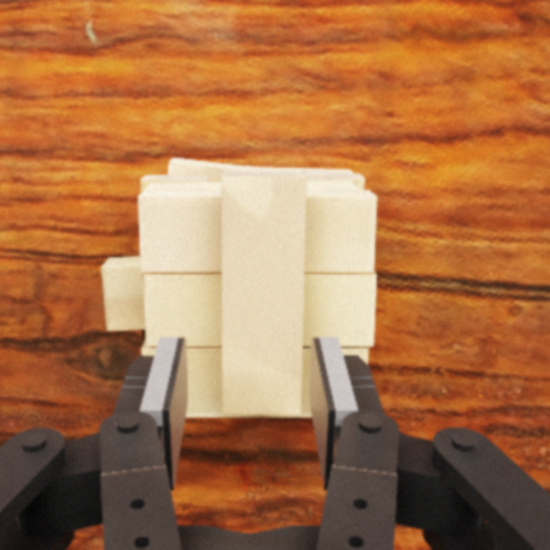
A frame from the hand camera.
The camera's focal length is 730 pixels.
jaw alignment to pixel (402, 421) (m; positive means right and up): +0.076, -0.106
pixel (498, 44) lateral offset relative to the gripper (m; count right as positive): +0.108
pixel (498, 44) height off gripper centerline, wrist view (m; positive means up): +0.068
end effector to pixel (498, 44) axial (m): 0.160
